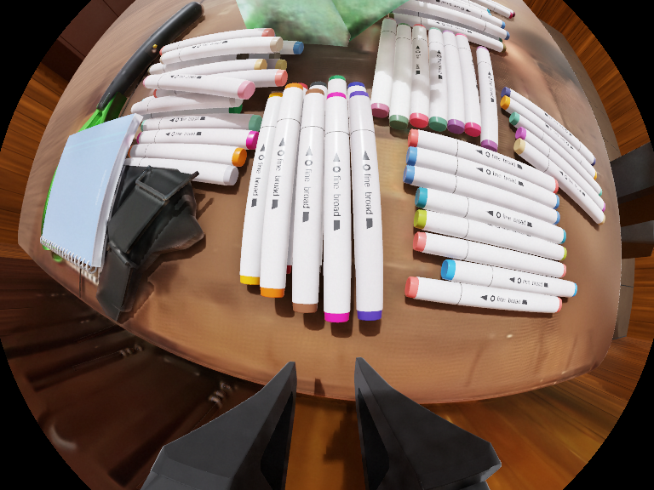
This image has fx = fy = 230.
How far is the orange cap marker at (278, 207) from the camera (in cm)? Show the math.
Real size ≈ 1.5 cm
Opposite edges: (265, 206), (291, 208)
Size in pixels = √((291 - 265)² + (208 - 206)²) = 26 px
Distance from the camera = focal length · real size / size in pixels = 230 · 1.5 / 26 = 13.3 cm
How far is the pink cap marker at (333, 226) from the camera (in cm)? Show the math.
Real size ≈ 1.5 cm
Opposite edges: (323, 226), (350, 226)
Size in pixels = 350 - 323 = 27 px
Distance from the camera = focal length · real size / size in pixels = 230 · 1.5 / 27 = 12.8 cm
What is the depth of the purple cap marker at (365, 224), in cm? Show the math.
Real size ≈ 1.5 cm
Opposite edges: (354, 225), (381, 224)
Size in pixels = √((381 - 354)² + (225 - 224)²) = 27 px
Distance from the camera = focal length · real size / size in pixels = 230 · 1.5 / 27 = 12.8 cm
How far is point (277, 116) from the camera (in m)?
0.157
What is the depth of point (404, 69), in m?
0.151
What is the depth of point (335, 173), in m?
0.132
